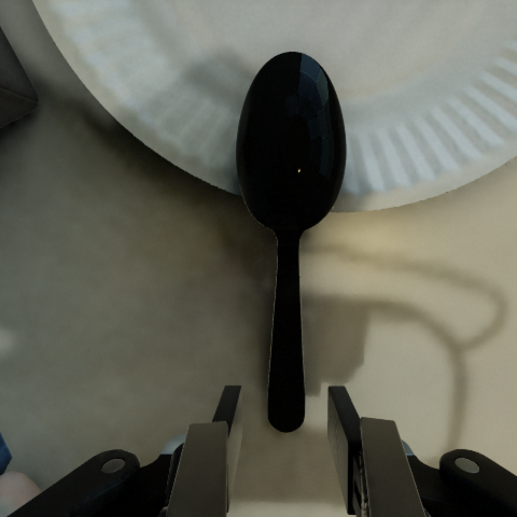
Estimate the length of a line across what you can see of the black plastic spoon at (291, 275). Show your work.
Actual span ~ 15.8 cm
Edges: (291, 51), (291, 431)
Span in the image = 431 - 51 = 380 px
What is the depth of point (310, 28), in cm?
12.2
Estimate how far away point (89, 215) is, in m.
0.136
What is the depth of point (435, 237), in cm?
13.8
